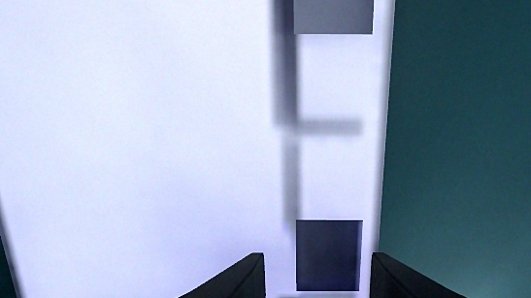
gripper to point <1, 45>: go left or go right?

left

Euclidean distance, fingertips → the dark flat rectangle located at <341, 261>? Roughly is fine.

1 cm

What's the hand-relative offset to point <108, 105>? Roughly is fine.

left 5 cm, up 4 cm, forward 1 cm

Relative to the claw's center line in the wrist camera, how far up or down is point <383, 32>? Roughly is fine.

up 5 cm

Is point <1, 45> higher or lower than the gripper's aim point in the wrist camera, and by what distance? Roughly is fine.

up 5 cm

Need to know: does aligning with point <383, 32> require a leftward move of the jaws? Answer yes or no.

no

